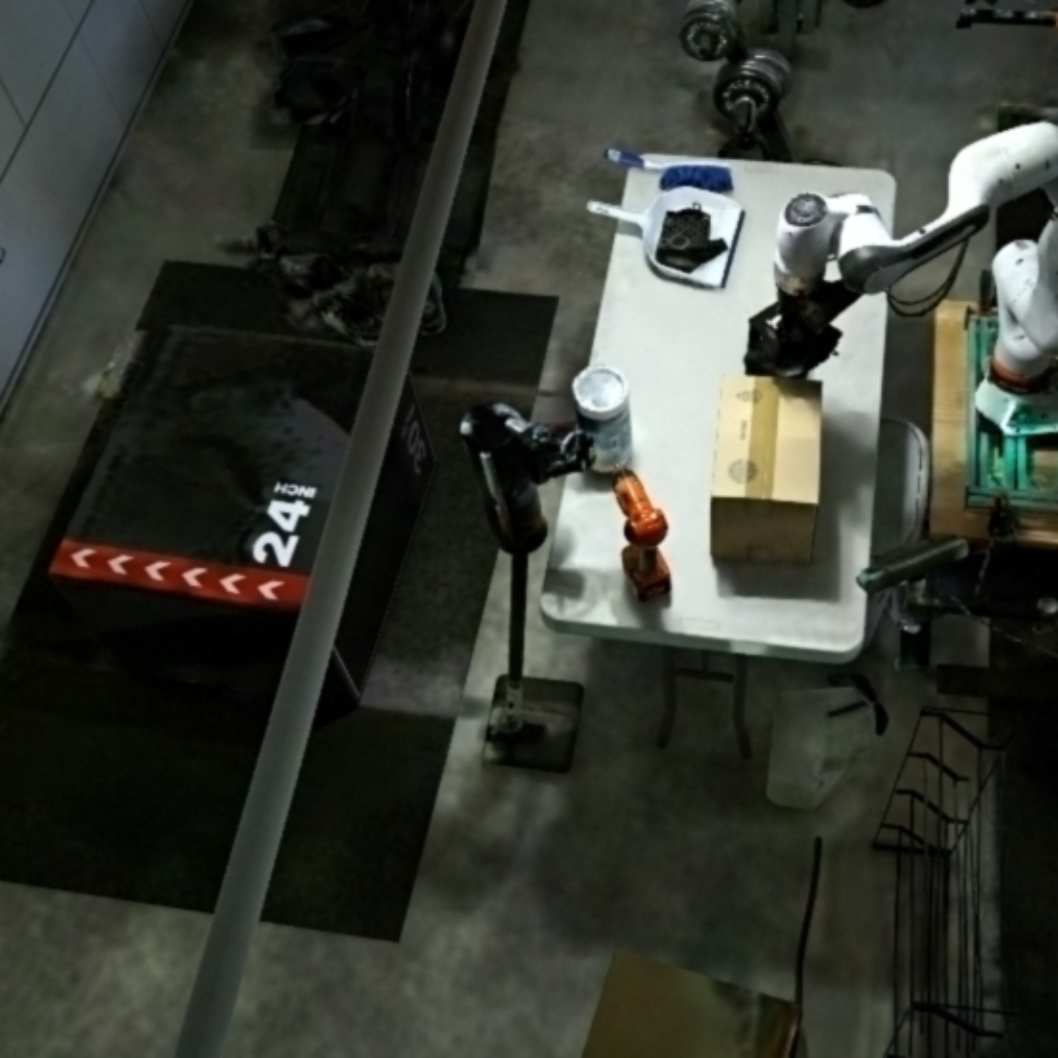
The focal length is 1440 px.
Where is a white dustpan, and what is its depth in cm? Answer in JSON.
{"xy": [730, 216], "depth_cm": 318.9}
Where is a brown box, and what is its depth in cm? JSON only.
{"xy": [761, 415], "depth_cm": 265.1}
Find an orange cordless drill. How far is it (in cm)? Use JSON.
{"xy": [642, 523], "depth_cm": 250.4}
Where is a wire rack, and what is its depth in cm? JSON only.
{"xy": [978, 744], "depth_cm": 271.6}
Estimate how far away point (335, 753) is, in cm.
350.8
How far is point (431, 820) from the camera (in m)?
3.41
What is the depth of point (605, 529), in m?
2.80
